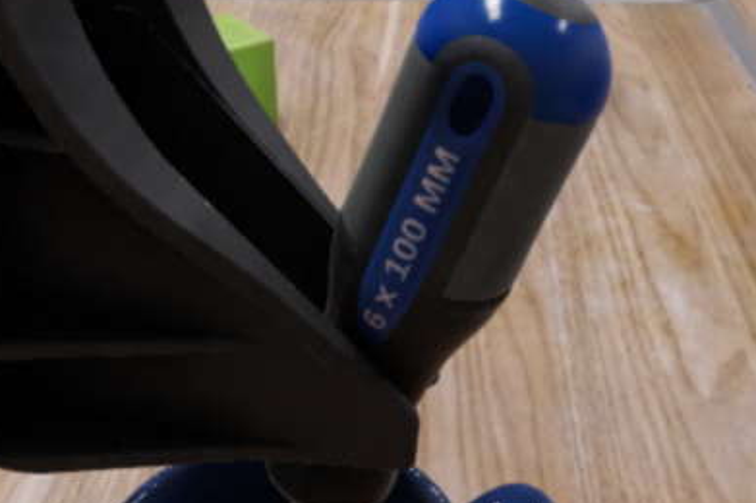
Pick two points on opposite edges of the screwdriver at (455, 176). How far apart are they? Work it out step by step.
Real size ≈ 3.2 cm
Endpoints: (373, 134), (544, 222)
Apparent size = √((544 - 373)² + (222 - 134)²) = 192 px
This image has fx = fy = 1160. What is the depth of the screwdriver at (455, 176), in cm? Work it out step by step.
Distance = focal length · real size / apparent size = 1160 · 3.2 / 192 = 19.3 cm
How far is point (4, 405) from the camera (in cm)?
21.0
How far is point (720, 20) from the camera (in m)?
0.839
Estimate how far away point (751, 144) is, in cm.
66.3
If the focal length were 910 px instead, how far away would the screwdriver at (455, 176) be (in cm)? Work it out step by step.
Distance = focal length · real size / apparent size = 910 · 3.2 / 192 = 15.2 cm
